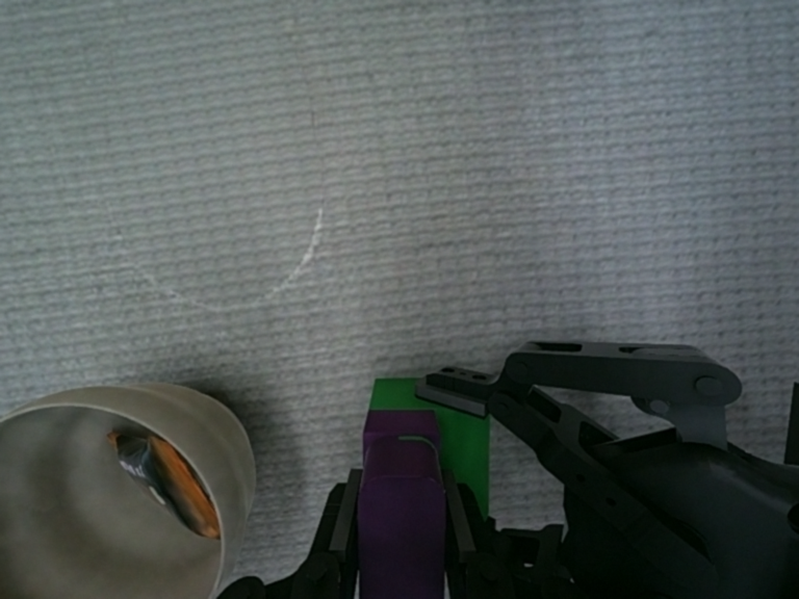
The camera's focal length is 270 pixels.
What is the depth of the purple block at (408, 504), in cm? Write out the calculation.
Physical size ≈ 2.8 cm
Opposite edges: (357, 504), (446, 504)
Size in pixels = 446 − 357 = 89 px
Depth = focal length × physical size ÷ size in pixels = 270 × 2.8 ÷ 89 = 8.5 cm
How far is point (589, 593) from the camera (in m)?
0.091
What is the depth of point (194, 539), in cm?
14.6
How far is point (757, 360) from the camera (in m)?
0.159
